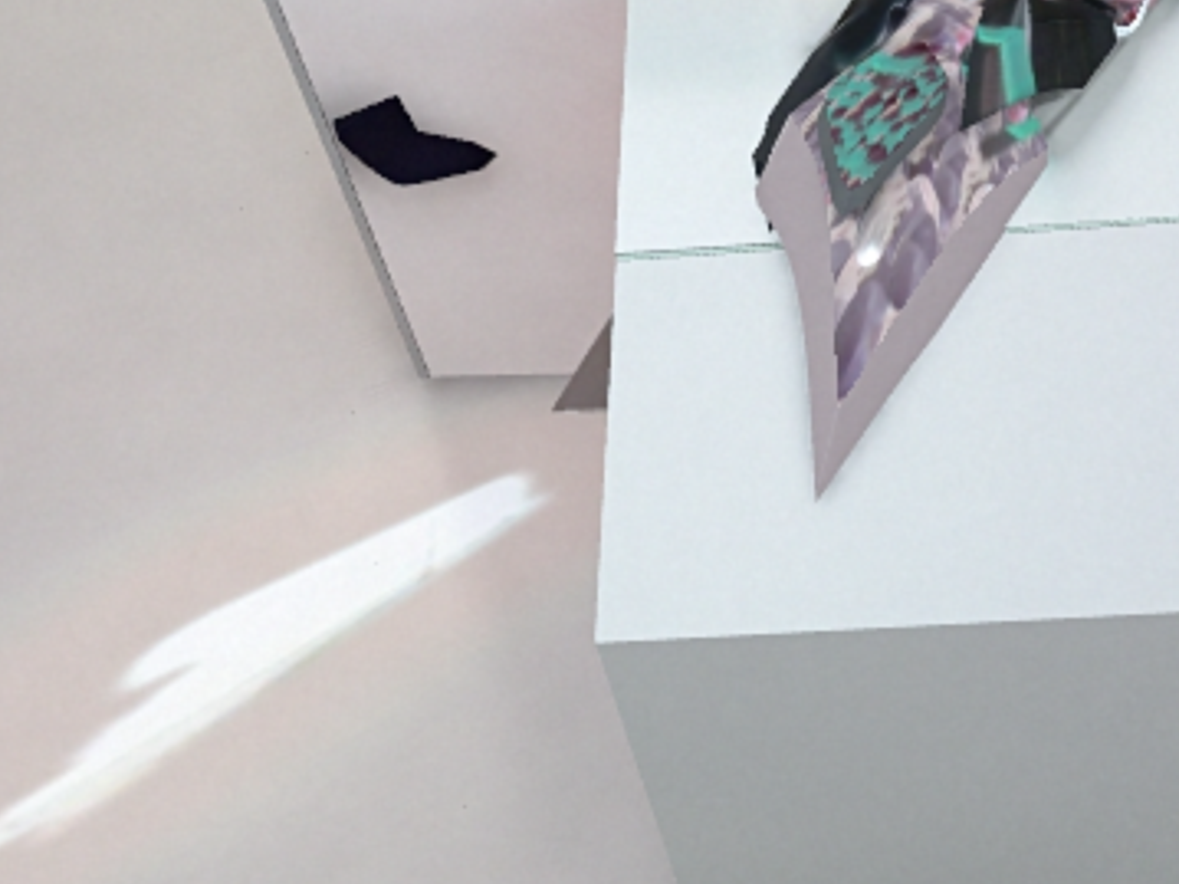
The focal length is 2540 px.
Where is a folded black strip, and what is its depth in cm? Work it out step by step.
Location: (1023, 34)
Endpoints: (972, 46), (1092, 75)
Apparent size = √((1092 - 972)² + (75 - 46)²) = 123 px
True size ≈ 13.1 cm
Depth = focal length × true size / apparent size = 2540 × 13.1 / 123 = 270.5 cm
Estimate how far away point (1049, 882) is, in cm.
276.0
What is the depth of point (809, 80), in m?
2.678
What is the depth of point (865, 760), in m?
2.529
